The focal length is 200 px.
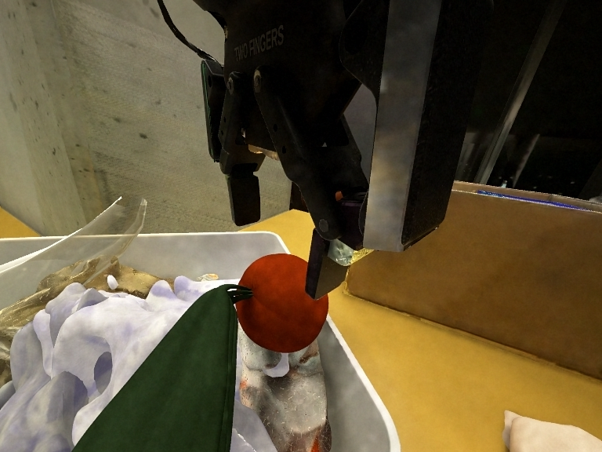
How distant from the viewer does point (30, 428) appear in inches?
4.88

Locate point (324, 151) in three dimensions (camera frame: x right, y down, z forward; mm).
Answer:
(9, -27, 72)

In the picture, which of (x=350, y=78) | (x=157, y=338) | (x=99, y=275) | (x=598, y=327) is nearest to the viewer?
(x=350, y=78)

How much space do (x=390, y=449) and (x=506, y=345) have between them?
16.78 inches

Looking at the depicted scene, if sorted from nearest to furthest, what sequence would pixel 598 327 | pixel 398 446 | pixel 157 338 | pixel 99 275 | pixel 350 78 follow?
pixel 350 78 → pixel 398 446 → pixel 157 338 → pixel 99 275 → pixel 598 327

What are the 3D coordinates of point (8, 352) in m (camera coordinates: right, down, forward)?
(-0.247, 0.107, 0.166)

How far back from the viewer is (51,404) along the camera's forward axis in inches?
5.17

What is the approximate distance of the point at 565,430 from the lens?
211mm

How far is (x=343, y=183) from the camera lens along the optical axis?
7.2 cm

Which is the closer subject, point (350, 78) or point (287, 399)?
point (350, 78)

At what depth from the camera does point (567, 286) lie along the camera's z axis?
0.995 ft

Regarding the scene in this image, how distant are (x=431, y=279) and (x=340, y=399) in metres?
0.32

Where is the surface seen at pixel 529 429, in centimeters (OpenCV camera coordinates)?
(25.7, 22.9, 22.1)

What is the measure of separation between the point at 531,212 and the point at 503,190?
0.37 metres

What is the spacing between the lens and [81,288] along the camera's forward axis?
0.18 meters

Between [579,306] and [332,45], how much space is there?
1.709 ft

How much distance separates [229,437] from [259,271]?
82 millimetres

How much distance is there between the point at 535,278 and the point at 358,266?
0.902 feet

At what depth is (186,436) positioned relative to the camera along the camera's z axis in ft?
0.23

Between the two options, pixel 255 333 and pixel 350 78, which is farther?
pixel 255 333

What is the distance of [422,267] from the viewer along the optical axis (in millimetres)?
375

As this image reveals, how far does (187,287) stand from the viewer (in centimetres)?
21.0

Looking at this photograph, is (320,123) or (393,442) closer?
(320,123)
